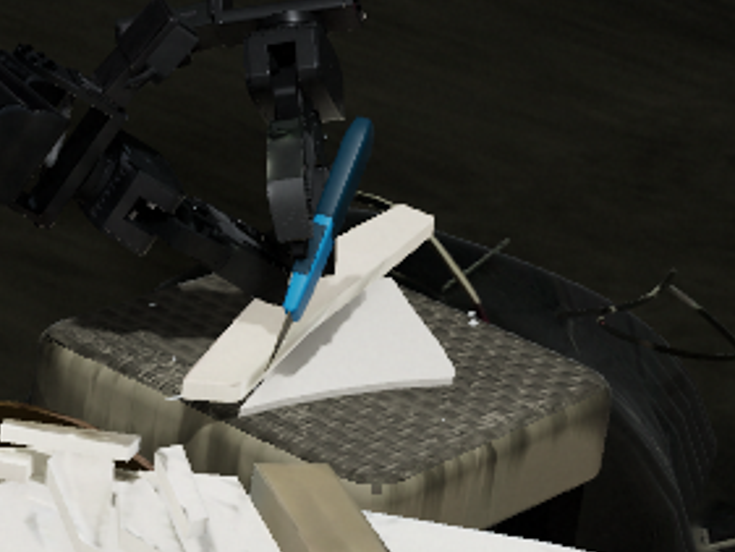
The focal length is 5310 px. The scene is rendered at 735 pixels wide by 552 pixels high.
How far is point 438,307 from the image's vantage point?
3.860 m

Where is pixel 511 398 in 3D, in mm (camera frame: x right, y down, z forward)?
(101, 86, 3724)

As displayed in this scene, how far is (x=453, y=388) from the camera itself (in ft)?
12.227

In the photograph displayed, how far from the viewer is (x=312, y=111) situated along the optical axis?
369.9cm

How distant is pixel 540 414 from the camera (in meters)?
3.711

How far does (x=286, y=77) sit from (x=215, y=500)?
385mm

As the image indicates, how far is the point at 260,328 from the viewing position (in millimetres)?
3721

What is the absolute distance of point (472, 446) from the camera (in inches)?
143.54

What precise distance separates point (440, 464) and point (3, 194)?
0.349 m

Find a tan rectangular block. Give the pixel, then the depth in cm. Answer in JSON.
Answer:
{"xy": [281, 493], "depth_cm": 342.9}

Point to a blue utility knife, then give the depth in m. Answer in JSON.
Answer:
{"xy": [338, 205], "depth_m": 3.662}

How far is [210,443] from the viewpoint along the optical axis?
143.00 inches

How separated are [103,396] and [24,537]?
15.14 inches

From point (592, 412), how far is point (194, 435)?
301 millimetres

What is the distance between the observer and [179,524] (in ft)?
11.005

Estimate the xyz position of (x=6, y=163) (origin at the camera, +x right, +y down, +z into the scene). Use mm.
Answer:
(-241, -75, 3545)
